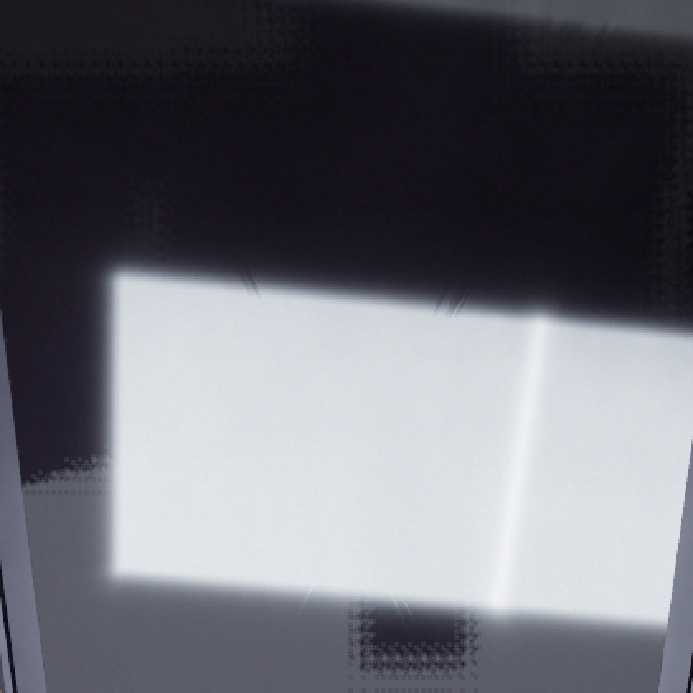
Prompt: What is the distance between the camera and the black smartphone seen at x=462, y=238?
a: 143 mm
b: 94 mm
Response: b: 94 mm

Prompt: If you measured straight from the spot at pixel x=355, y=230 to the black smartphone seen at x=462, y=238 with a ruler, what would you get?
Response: 10 mm

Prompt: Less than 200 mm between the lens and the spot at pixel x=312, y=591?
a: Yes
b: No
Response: a: Yes

